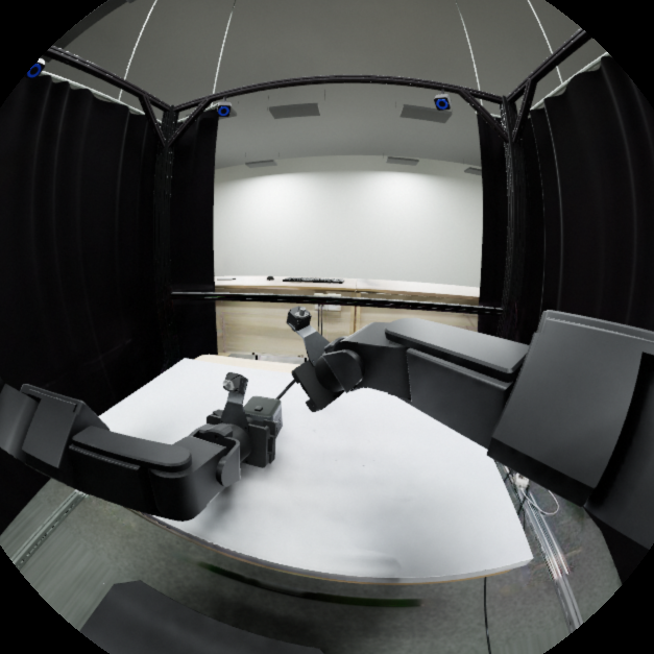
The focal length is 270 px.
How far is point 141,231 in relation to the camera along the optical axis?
55.86 inches

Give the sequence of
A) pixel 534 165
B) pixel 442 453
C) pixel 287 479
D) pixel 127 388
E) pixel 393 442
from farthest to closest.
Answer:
pixel 127 388
pixel 534 165
pixel 393 442
pixel 442 453
pixel 287 479

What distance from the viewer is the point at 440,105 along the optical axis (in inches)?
38.15

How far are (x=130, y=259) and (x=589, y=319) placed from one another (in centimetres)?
193.5

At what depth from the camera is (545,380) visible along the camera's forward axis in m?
0.120

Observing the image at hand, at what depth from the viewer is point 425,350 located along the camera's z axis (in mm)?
214

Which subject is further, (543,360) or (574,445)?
(543,360)

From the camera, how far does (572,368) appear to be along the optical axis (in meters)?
0.107

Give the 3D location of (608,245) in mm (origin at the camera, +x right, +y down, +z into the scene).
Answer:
(1098, -316, 607)

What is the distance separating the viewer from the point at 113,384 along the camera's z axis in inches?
50.41

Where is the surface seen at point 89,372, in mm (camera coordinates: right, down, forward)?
(-1325, 257, 1083)

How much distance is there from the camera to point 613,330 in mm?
92

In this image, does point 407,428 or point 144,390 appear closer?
point 407,428

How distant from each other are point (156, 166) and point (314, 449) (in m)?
1.733

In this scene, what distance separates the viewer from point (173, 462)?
0.209 m

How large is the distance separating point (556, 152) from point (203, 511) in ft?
5.801

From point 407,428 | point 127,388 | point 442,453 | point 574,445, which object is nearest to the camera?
point 574,445

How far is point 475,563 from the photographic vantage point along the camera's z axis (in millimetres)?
197

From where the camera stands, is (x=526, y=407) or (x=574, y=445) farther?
(x=526, y=407)

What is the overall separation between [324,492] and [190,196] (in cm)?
170.4

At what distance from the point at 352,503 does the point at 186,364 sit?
0.624 meters

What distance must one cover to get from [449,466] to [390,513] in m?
0.137

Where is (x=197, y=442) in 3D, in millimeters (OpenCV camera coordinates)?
(-155, 139, 279)
